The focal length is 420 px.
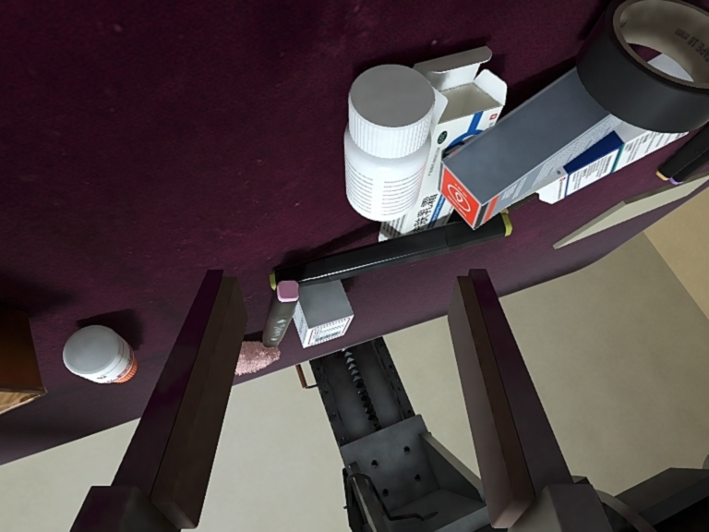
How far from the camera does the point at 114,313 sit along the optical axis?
0.24 m

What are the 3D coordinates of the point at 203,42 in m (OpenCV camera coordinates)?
(-0.043, -0.063, 0.118)

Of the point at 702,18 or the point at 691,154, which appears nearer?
the point at 702,18

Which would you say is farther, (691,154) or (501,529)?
(501,529)

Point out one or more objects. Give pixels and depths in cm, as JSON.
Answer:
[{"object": "white pill bottle", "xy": [387, 198], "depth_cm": 16.6}]

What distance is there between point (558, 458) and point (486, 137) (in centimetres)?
14.4

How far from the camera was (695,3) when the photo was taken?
0.537 ft

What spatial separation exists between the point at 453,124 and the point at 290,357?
0.38 m

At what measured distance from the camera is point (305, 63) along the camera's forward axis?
5.37 inches

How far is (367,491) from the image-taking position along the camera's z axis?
0.53m

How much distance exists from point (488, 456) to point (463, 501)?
1.630ft

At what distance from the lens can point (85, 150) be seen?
13.5 centimetres

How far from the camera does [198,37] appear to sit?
116mm

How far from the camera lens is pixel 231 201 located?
186 mm

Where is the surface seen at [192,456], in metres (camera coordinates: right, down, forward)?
(-0.026, 0.031, 0.068)

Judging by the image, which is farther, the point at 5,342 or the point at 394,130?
the point at 5,342

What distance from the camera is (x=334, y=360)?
76.1 centimetres

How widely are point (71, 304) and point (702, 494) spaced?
25.84 inches
